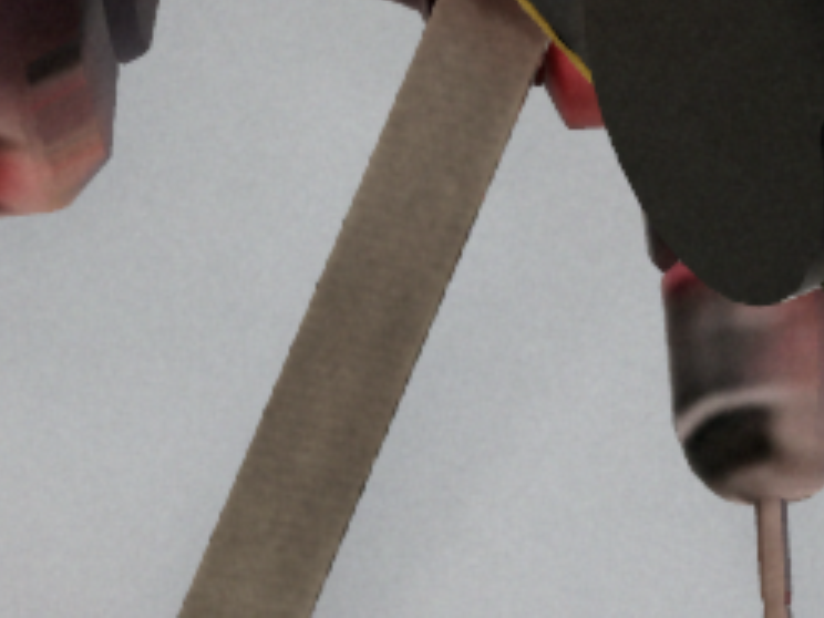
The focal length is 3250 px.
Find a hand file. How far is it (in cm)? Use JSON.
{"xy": [493, 34], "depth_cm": 70.6}
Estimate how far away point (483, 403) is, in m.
0.725
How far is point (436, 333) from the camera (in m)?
0.732
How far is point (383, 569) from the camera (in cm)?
71.0
